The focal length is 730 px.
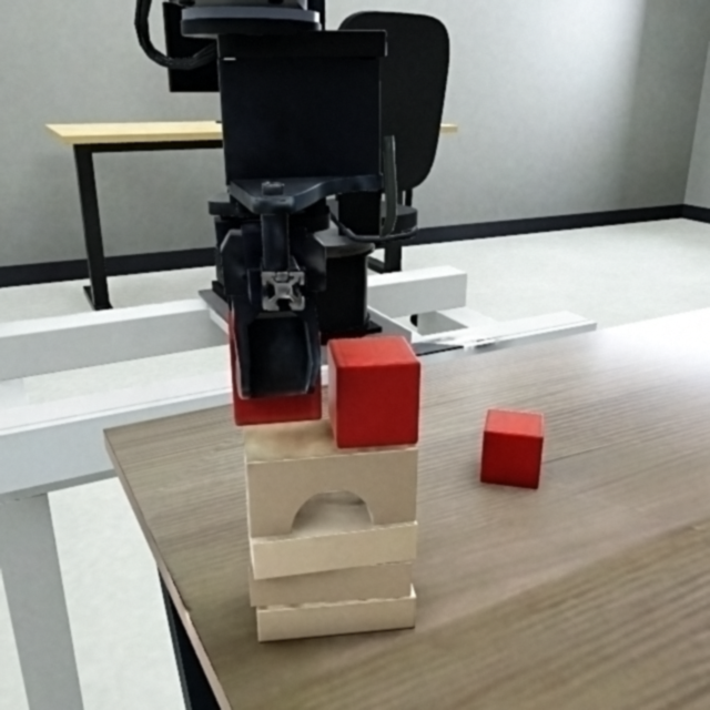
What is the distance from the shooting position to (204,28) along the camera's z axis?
197 millimetres

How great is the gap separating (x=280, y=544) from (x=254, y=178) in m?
0.125

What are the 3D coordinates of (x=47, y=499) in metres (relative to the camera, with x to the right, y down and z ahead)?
(-0.228, 0.107, 0.543)

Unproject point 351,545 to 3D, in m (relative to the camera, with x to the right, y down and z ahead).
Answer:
(-0.001, 0.068, 0.262)

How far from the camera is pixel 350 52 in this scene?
204mm

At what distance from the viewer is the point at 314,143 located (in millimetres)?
213

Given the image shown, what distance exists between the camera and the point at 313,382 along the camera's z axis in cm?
22.6

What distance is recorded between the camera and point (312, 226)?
206 millimetres

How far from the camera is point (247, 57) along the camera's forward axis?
0.657ft

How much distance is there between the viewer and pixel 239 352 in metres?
0.216

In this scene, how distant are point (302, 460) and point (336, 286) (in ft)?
1.115

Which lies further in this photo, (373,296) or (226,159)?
(373,296)

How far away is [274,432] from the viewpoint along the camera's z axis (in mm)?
268

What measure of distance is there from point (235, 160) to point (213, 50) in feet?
0.114

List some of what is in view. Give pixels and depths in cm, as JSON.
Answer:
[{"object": "pale wooden block", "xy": [307, 587], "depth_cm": 26.8}, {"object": "wooden arch block", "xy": [275, 462], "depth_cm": 24.8}, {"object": "red cube", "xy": [373, 397], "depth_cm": 24.9}]

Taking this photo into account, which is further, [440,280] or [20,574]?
[440,280]

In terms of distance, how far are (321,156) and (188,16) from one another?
2.04 inches

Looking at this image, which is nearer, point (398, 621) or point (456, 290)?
point (398, 621)
